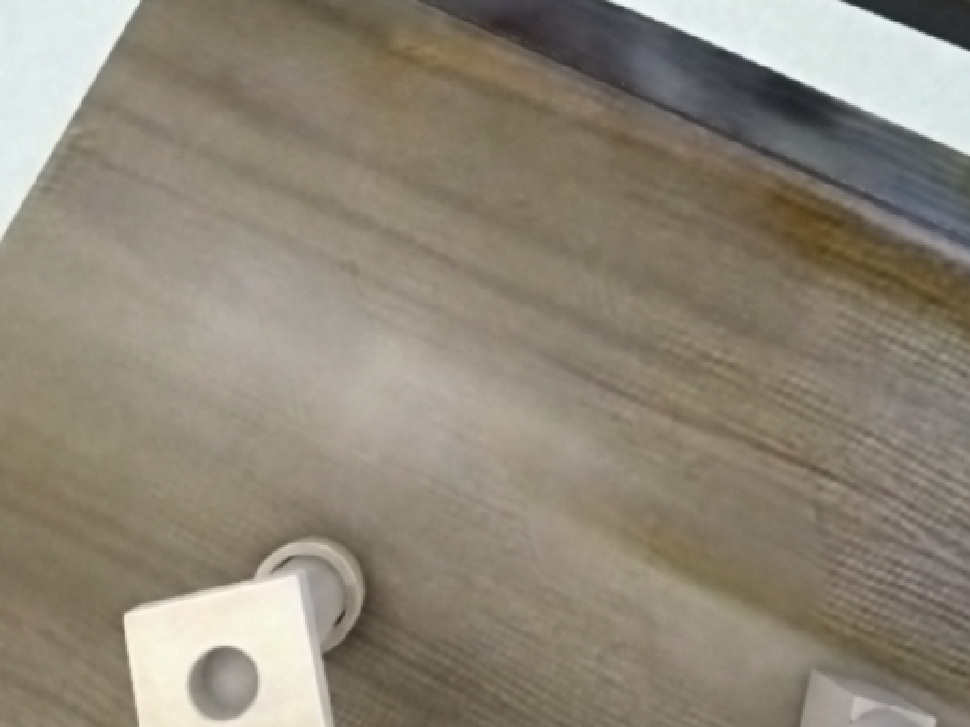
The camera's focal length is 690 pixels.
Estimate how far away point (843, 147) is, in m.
0.290
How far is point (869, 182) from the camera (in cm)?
28.8
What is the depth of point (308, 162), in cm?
29.5
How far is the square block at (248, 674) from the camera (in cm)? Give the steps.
Physical size ≈ 4.7 cm
Edge pixels: (134, 701), (321, 658)
Apparent size = sqrt((321 - 134)^2 + (701 - 658)^2) = 192 px
Distance from the camera = focal length * physical size / apparent size = 690 * 4.7 / 192 = 16.9 cm
